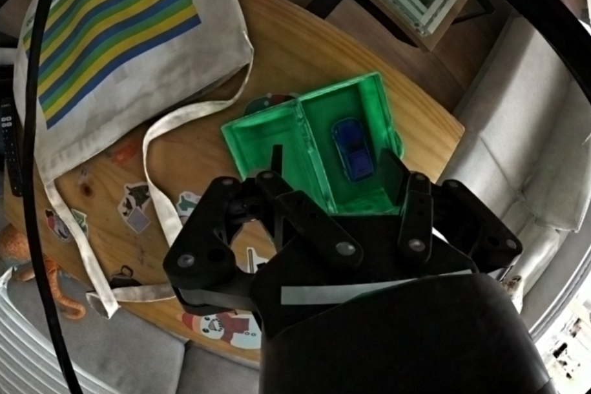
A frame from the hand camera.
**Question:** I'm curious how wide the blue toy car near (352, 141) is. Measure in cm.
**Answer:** 3.2 cm.

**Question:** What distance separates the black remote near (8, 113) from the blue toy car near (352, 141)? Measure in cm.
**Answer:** 48.9 cm.

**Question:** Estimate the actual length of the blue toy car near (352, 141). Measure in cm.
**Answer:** 6.8 cm.

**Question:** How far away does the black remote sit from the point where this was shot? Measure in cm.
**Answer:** 22.6 cm.

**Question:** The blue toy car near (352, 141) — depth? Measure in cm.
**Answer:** 25.9 cm.

